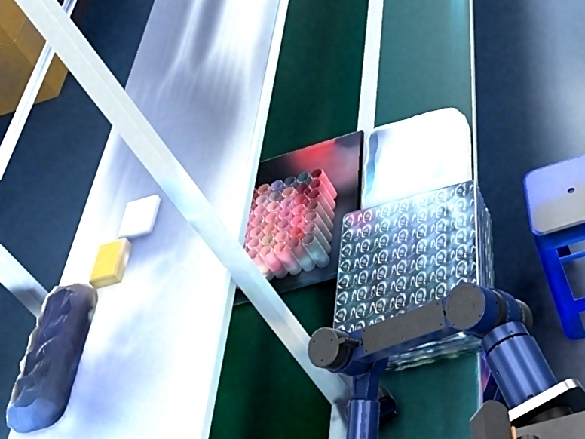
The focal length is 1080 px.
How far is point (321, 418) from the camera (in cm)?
249.6
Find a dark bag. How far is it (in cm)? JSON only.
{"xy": [38, 377], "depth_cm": 209.2}
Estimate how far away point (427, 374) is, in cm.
244.9
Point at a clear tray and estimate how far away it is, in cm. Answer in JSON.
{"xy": [395, 357], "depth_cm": 246.2}
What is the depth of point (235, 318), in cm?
284.7
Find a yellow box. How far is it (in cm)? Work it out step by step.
Pixel: (105, 263)
Endpoints: (103, 287), (117, 240)
Span in the image = sqrt((117 - 103)**2 + (287 - 240)**2) = 49 px
Actual span ~ 11.1 cm
Depth = focal length * actual span / span in the image = 1080 * 11.1 / 49 = 244.7 cm
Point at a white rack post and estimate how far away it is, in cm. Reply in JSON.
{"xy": [161, 158], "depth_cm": 196.5}
